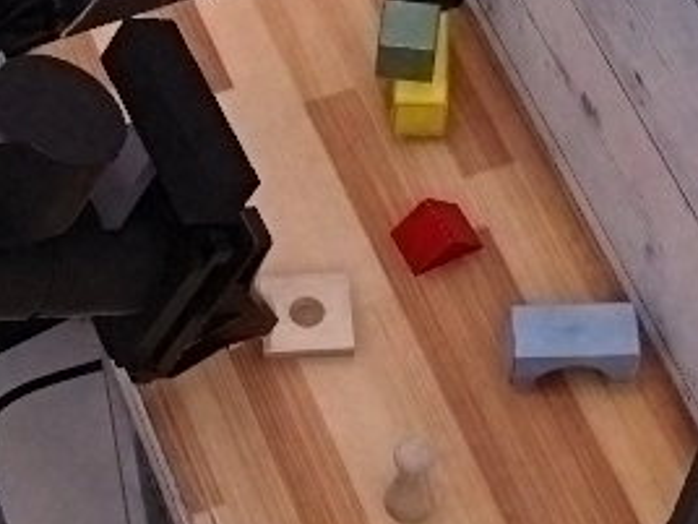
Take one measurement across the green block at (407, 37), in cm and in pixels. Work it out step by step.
Physical span: about 3.9 cm
Edges: (403, 80), (412, 3)
Apparent span = sqrt((412 - 403)^2 + (80 - 3)^2) = 78 px
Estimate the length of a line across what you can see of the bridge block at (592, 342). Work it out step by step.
Physical span: about 6.4 cm
Edges: (505, 345), (640, 341)
Apparent span = sqrt((640 - 505)^2 + (345 - 341)^2) = 135 px
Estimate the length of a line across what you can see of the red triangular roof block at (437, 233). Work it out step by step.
Physical span: about 3.9 cm
Edges: (401, 255), (465, 216)
Apparent span = sqrt((465 - 401)^2 + (255 - 216)^2) = 75 px
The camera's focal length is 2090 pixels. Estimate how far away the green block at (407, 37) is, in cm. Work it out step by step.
Depth = focal length * physical span / apparent span = 2090 * 3.9 / 78 = 104.5 cm
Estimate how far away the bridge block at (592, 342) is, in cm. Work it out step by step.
Depth = focal length * physical span / apparent span = 2090 * 6.4 / 135 = 99.1 cm
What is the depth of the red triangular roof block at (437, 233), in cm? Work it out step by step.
Depth = focal length * physical span / apparent span = 2090 * 3.9 / 75 = 108.7 cm
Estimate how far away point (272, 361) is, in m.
1.033
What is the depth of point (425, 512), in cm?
98.4
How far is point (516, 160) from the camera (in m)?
1.088
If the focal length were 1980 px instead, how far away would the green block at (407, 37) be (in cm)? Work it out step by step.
Depth = focal length * physical span / apparent span = 1980 * 3.9 / 78 = 99.0 cm
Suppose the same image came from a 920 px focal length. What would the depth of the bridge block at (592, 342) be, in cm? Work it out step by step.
Depth = focal length * physical span / apparent span = 920 * 6.4 / 135 = 43.6 cm
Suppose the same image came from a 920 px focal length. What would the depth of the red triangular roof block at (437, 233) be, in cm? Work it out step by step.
Depth = focal length * physical span / apparent span = 920 * 3.9 / 75 = 47.8 cm
